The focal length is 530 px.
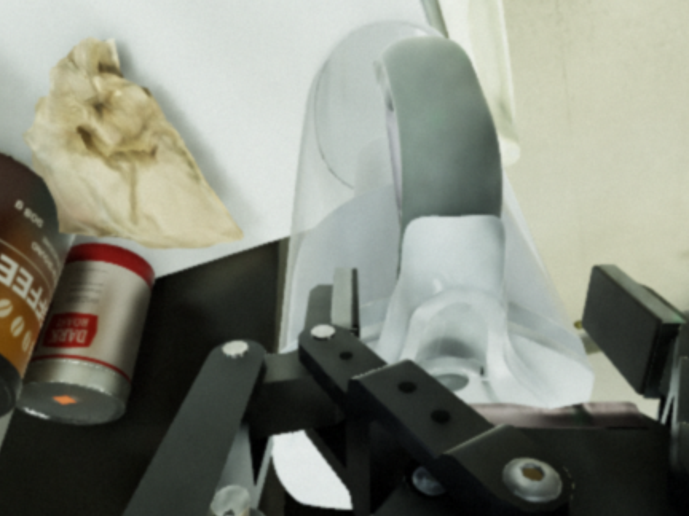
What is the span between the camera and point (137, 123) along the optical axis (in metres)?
0.35

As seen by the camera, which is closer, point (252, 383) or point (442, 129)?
point (252, 383)

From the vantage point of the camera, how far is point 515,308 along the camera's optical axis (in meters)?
0.20

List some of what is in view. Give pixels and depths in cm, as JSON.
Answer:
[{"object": "brown paper bag", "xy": [150, 199], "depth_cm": 37.9}]

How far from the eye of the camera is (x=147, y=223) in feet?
1.27

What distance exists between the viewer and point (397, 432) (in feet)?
0.27

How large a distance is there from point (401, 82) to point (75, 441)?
469mm

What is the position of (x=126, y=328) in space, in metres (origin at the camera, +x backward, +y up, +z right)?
(-0.482, -0.064, -0.194)

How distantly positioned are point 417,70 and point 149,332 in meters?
0.44

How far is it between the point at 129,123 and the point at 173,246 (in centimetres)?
11.0

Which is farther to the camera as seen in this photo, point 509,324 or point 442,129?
point 509,324

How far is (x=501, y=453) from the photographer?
72 mm

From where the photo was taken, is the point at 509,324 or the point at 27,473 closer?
the point at 509,324

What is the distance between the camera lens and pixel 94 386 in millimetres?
433

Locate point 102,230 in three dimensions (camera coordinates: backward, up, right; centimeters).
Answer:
(-40.9, 2.1, -18.2)

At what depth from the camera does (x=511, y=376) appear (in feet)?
0.61

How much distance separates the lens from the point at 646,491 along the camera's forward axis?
0.250 feet
